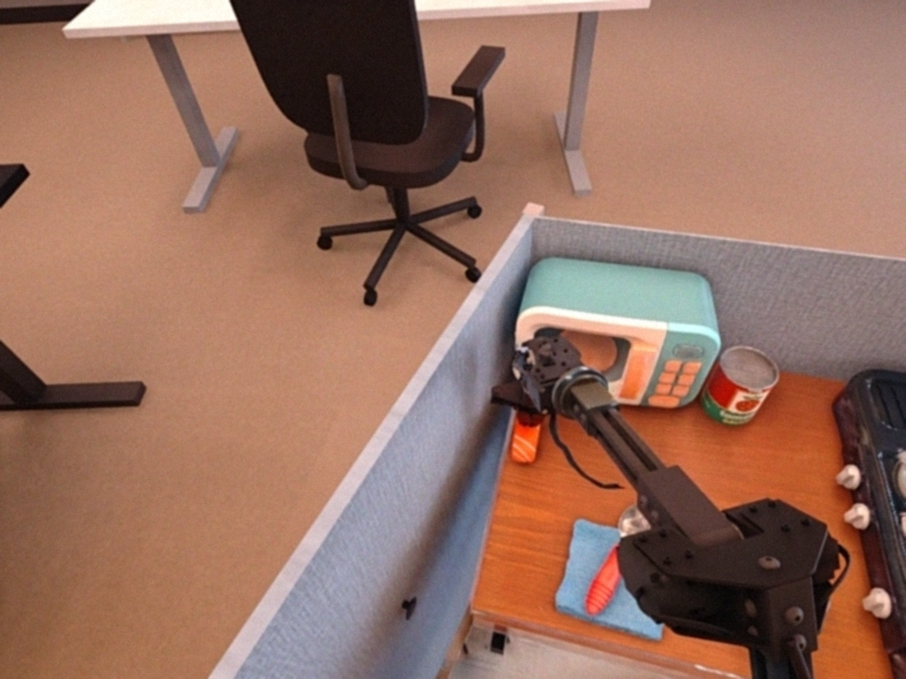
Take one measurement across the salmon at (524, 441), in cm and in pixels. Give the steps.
Actual span ≈ 4.3 cm
Edge pixels: (521, 461), (528, 426)
Span in the image = √((528 − 521)² + (461 − 426)²) = 36 px
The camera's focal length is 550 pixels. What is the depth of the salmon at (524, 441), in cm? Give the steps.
Depth = focal length × actual span / span in the image = 550 × 4.3 / 36 = 65.7 cm
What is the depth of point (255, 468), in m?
1.494
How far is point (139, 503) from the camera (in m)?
1.442
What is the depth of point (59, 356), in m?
1.790
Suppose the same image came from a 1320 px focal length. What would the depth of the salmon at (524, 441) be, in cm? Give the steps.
Depth = focal length × actual span / span in the image = 1320 × 4.3 / 36 = 157.7 cm
